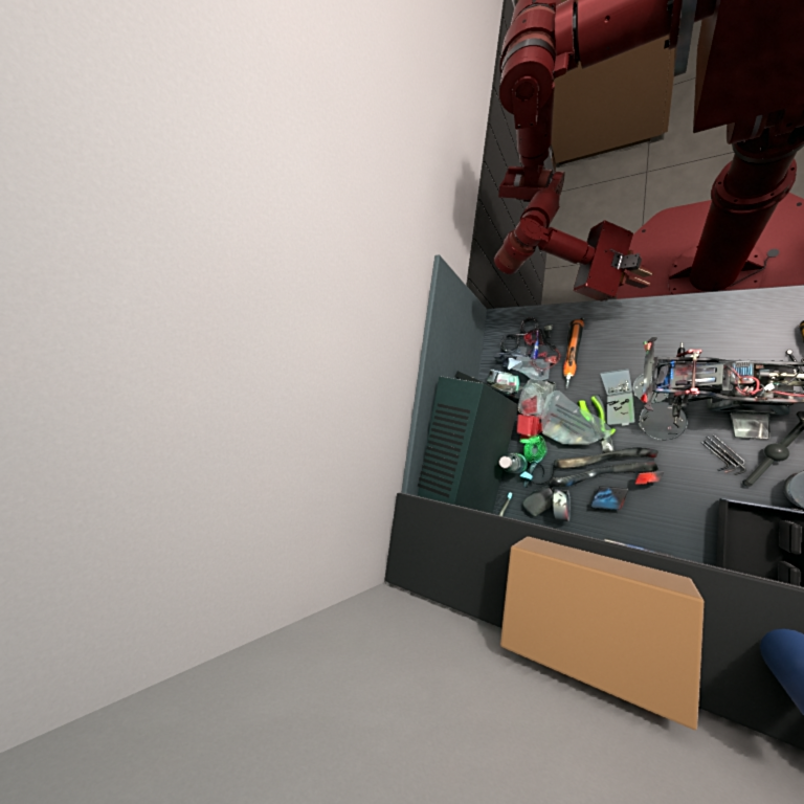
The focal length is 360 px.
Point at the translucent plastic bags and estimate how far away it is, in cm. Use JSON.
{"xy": [571, 422], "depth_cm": 89.5}
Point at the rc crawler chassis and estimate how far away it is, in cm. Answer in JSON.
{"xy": [689, 374], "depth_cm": 68.8}
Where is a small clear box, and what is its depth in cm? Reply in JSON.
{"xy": [749, 426], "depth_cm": 74.7}
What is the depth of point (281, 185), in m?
0.489
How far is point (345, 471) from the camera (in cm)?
63.9
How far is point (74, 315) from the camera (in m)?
0.319
